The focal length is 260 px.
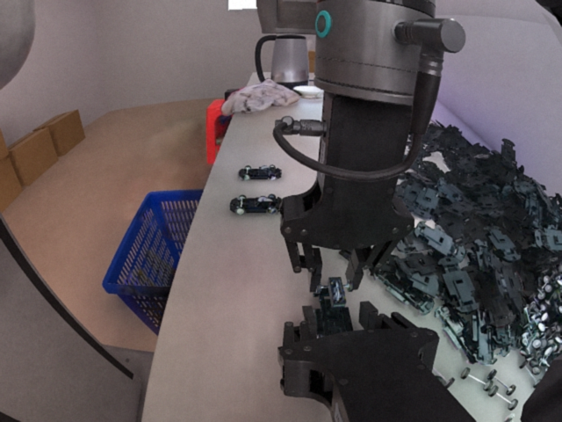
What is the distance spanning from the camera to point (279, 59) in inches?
32.84

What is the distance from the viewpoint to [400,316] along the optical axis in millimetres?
156

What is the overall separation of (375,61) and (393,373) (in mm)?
129

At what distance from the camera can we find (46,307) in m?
0.251

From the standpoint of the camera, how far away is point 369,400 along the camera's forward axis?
7.7 centimetres

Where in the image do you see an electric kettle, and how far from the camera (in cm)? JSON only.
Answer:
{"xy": [284, 58], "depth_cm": 82.5}

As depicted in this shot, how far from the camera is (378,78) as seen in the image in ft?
0.299

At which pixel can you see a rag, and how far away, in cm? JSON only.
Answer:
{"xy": [253, 99], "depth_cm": 69.2}

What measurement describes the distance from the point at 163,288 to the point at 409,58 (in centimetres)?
67.5

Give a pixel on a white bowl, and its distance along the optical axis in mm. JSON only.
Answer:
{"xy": [310, 90], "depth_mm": 846}

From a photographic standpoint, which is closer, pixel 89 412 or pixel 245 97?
pixel 89 412

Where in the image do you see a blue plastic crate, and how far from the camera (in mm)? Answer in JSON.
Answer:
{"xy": [135, 224], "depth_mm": 811}

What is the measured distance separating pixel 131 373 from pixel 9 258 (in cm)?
39.3

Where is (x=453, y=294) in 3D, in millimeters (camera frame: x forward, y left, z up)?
(196, -157, -76)

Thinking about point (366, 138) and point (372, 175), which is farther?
point (366, 138)

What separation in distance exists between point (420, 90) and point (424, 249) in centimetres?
22.5

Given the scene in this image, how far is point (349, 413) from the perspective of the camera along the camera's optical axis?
0.071m

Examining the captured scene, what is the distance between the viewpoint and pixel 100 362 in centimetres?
34.9

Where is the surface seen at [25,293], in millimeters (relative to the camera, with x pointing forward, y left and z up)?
(214, 329, -106)

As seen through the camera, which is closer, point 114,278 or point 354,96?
point 354,96

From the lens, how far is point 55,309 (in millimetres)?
269
